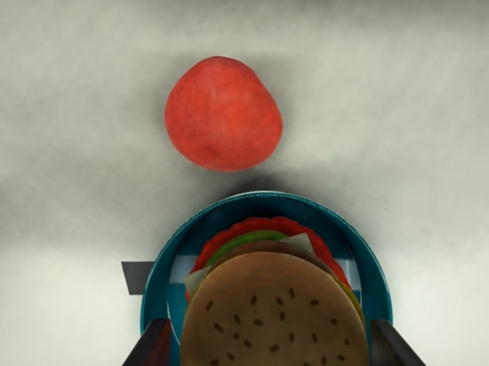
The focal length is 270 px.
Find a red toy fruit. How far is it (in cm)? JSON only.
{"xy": [217, 115], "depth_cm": 9.9}
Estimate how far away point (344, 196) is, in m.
0.15
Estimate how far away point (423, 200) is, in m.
0.15
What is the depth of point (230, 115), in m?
0.10
